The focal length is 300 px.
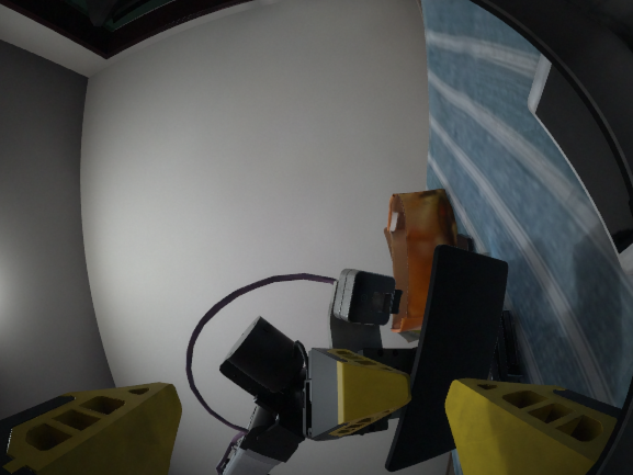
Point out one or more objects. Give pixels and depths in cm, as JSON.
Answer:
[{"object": "dark slab", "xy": [512, 342], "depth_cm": 23.9}, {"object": "black slab", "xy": [463, 308], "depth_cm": 14.4}]

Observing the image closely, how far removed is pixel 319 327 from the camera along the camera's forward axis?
1666 millimetres

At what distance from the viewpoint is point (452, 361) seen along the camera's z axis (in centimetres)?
14.0

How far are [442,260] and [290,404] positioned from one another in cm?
23.9

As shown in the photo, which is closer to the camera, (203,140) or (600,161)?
(600,161)

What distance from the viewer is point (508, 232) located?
26.0 cm

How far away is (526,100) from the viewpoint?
0.613 feet

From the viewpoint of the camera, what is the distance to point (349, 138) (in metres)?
1.586

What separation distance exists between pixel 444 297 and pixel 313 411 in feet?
0.336

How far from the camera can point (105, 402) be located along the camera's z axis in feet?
0.201

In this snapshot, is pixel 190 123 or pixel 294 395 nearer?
pixel 294 395

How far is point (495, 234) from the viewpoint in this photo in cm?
29.1

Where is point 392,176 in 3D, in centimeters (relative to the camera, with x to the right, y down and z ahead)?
(41.5, -33.9, 156.7)

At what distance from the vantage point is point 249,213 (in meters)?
1.684

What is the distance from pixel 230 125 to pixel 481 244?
5.497ft

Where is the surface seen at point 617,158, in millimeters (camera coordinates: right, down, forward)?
(15, -4, 9)

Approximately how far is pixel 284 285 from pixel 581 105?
5.385ft

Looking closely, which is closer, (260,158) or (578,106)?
(578,106)
